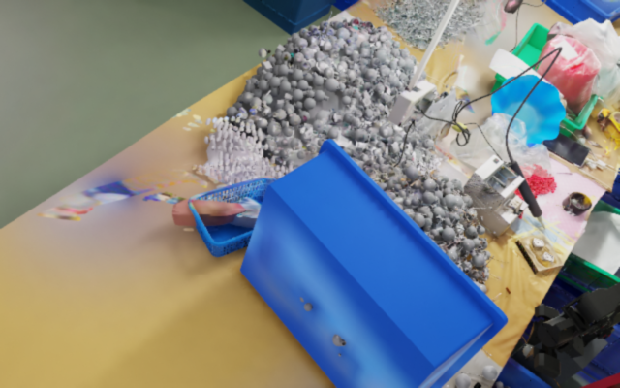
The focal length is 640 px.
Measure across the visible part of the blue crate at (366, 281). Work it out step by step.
Actual size ≈ 60.9 cm
Edge pixels: (266, 191), (449, 379)
Apparent size = √((449 - 266)² + (379 - 191)²) = 262 px
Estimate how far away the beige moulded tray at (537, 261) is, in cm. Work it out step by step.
Actual size ≈ 12.2 cm
Edge pixels: (528, 235), (549, 270)
Apparent size = √((549 - 528)² + (270 - 235)²) = 41 px
Depth = focal length × actual size / apparent size = 640 × 12.2 / 41 = 190.4 cm
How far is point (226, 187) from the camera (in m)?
1.697
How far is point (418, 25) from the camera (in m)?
2.510
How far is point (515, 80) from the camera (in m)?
2.205
